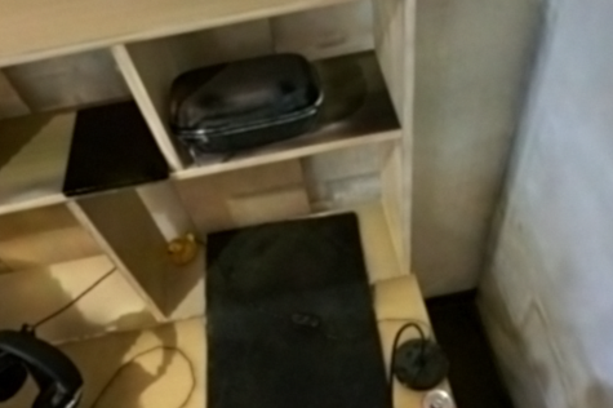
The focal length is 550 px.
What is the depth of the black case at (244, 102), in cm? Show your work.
Physical size: about 25.3 cm
Edges: (169, 126), (319, 80)
Size in the image = sqrt((319 - 169)^2 + (126 - 80)^2) = 157 px
Distance = focal length * physical size / size in the image = 550 * 25.3 / 157 = 88.6 cm
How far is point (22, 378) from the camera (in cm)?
110.3
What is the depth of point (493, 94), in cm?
128.5
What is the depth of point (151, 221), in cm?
134.1
